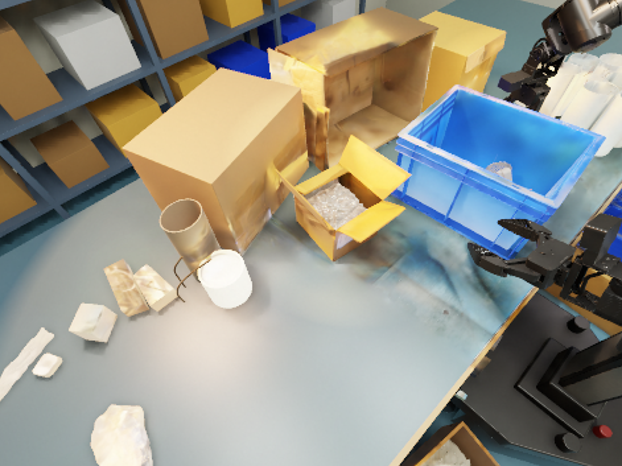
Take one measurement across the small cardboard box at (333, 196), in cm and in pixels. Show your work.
Real size ≈ 30.6 cm
Opposite edges: (297, 220), (391, 161)
Size in pixels = √((391 − 297)² + (220 − 161)²) = 111 px
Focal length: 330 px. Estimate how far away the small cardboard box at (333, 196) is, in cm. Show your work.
Depth = focal length × real size / size in pixels = 330 × 30.6 / 111 = 91.0 cm
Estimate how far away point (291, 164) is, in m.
1.01
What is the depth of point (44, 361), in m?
0.78
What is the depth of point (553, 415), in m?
1.08
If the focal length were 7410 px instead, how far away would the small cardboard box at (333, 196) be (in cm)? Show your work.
Depth = focal length × real size / size in pixels = 7410 × 30.6 / 111 = 2042.8 cm
